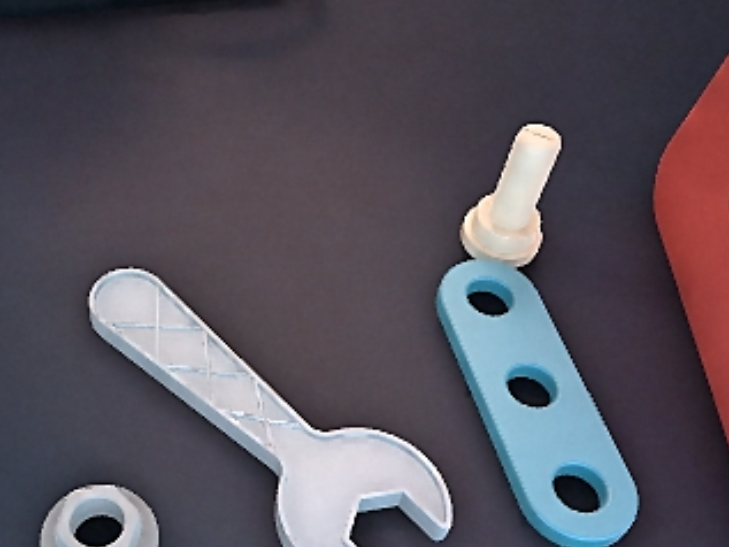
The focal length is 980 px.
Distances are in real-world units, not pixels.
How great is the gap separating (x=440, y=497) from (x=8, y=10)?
266mm

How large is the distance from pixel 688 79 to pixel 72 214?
255 millimetres

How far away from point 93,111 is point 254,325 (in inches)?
4.62

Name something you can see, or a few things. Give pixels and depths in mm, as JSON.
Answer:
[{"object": "white plastic nut", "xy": [60, 543], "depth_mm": 248}, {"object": "light blue plastic strip", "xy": [486, 348], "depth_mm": 316}, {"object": "white plastic wrench", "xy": [311, 525], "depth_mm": 268}, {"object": "white plastic bolt", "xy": [493, 228], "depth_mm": 340}]

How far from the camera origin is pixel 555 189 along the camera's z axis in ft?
1.238

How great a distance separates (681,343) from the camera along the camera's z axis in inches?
13.36

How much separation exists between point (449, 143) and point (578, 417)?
127 millimetres

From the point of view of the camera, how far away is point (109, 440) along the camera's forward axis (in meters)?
0.281

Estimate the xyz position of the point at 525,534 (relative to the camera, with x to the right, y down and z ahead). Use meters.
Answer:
(0.044, 0.074, 0.285)

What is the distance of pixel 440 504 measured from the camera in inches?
11.00

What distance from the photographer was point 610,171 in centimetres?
38.8

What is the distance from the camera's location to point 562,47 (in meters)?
0.433

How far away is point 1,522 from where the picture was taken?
25.9 centimetres

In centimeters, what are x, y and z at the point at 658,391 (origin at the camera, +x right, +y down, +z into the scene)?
(9.0, 3.8, 32.5)

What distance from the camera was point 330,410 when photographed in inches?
11.84
